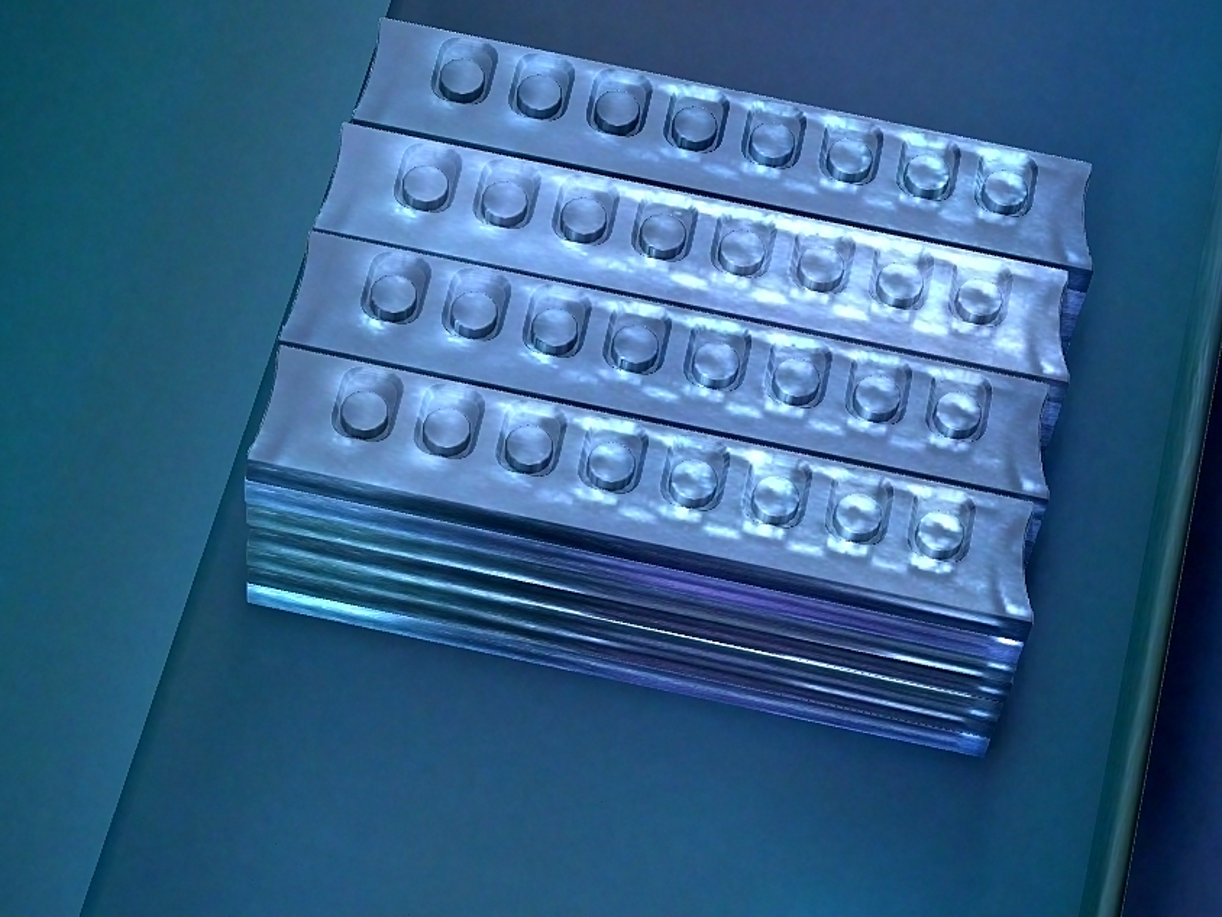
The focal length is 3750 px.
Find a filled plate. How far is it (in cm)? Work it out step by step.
Location: (395, 193)
Endpoints: (334, 168), (1059, 336)
Size in pixels = √((1059 − 334)² + (336 − 168)²) = 744 px
Real size ≈ 18.4 cm
Depth = focal length × real size / size in pixels = 3750 × 18.4 / 744 = 92.7 cm
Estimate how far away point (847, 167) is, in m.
0.943
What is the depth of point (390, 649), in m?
0.939
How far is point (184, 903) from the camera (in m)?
0.898
